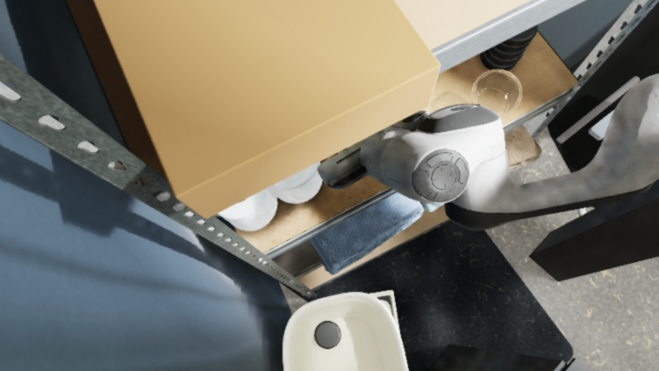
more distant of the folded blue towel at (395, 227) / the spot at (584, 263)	spot at (584, 263)
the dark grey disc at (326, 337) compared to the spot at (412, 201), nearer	spot at (412, 201)
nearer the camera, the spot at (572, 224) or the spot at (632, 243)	spot at (632, 243)
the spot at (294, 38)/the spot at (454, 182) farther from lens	spot at (454, 182)
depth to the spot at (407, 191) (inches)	22
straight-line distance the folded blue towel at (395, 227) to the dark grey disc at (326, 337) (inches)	18
